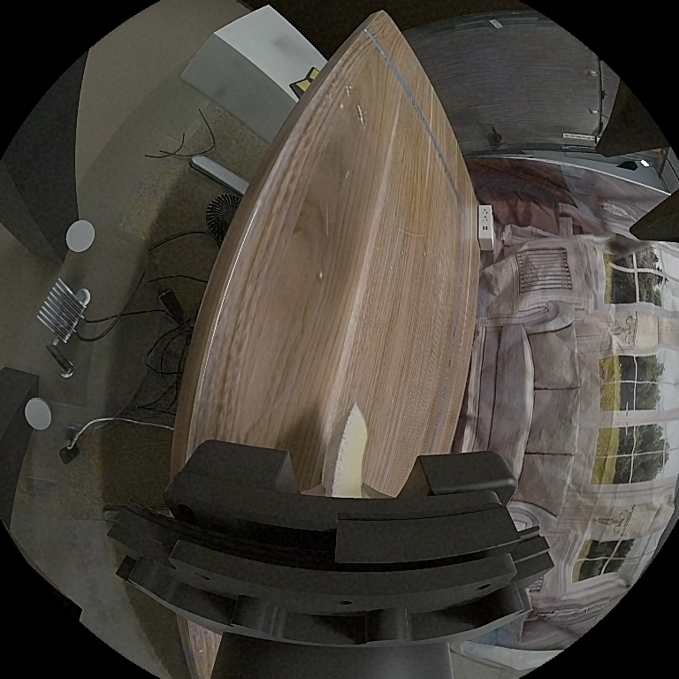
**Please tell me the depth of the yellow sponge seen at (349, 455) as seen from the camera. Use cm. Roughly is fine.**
13 cm

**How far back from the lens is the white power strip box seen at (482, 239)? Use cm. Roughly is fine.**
69 cm

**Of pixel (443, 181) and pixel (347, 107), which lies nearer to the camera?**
pixel (347, 107)

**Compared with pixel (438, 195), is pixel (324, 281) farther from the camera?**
nope

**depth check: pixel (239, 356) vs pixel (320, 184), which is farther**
pixel (320, 184)

